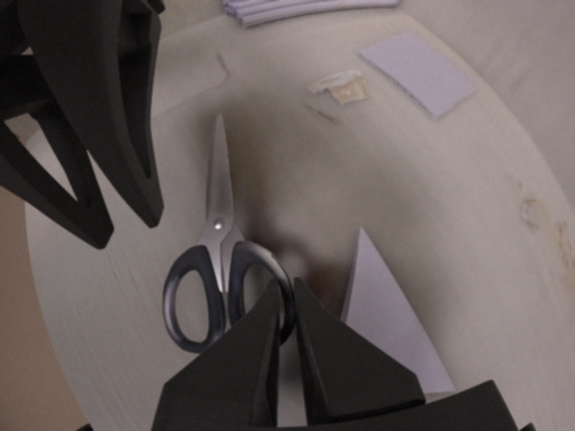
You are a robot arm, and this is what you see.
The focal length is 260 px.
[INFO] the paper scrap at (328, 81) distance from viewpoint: 19 centimetres
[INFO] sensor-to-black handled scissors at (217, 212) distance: 12 centimetres
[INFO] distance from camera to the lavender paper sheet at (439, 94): 19 centimetres
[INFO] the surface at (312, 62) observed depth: 20 centimetres
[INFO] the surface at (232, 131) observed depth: 18 centimetres
